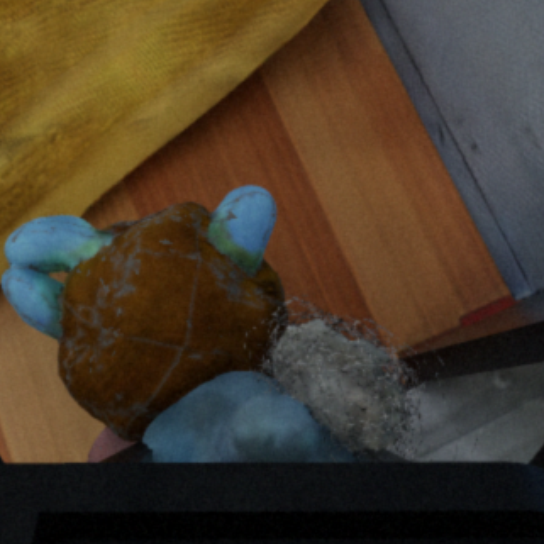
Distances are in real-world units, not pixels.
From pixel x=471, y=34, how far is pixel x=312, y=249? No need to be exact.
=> ~3 inches
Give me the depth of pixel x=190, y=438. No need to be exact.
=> ~5 inches
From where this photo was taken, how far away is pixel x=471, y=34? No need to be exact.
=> ~9 inches
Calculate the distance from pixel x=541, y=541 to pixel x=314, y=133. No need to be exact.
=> ~9 inches
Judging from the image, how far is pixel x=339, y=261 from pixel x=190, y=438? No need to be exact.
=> ~5 inches
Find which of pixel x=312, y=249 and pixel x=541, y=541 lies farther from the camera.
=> pixel x=312, y=249
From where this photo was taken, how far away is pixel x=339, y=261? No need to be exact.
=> ~10 inches
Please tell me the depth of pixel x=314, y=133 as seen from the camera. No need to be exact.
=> ~10 inches
